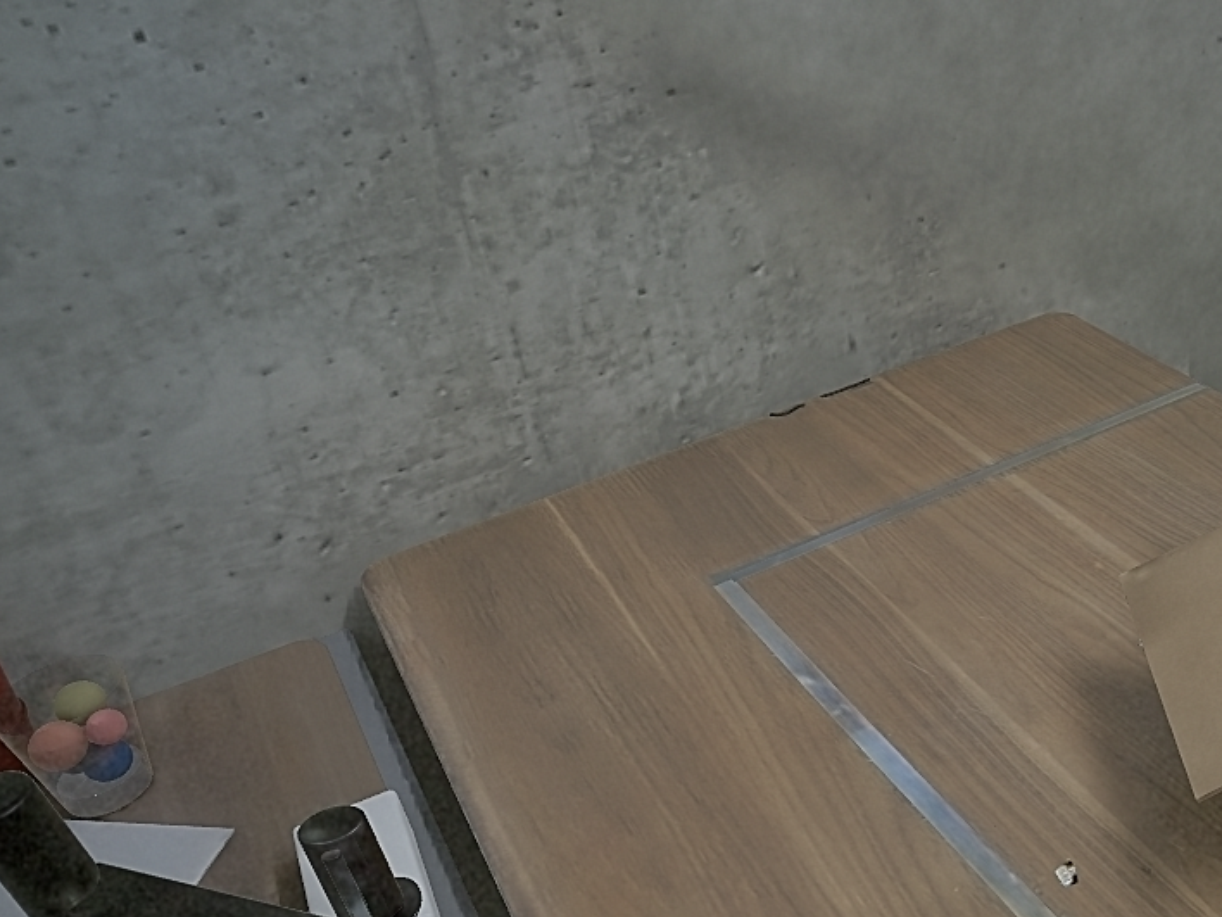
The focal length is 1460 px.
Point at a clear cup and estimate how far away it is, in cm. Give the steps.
Location: (94, 764)
Endpoints: (46, 665), (90, 816)
Size in pixels = √((90 - 46)² + (816 - 665)²) = 157 px
Physical size ≈ 12.3 cm
Distance from the camera = focal length · physical size / size in pixels = 1460 · 12.3 / 157 = 114.4 cm
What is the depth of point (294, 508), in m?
1.237
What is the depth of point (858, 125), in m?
1.289
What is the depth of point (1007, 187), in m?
1.384
